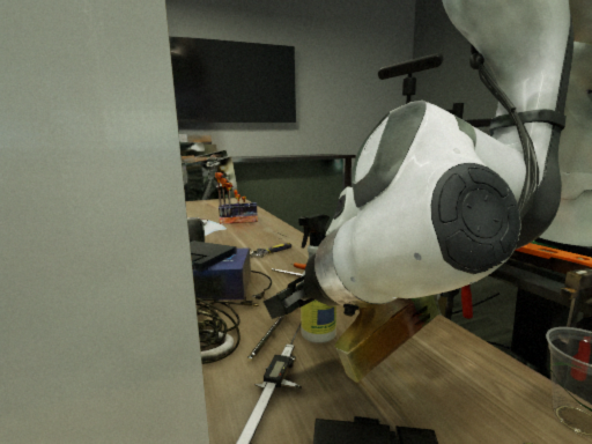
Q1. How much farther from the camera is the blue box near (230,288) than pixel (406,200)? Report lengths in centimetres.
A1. ~58.5 cm.

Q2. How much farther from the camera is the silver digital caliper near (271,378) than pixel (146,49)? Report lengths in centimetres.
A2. ~32.9 cm.

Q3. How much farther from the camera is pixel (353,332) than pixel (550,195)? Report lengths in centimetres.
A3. ~6.1 cm.

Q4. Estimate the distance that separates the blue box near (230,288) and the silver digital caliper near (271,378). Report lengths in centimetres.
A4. ~32.6 cm.

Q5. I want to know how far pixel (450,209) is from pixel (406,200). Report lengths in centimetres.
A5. ~2.9 cm.

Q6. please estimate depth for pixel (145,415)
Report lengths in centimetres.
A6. ~22.9 cm.

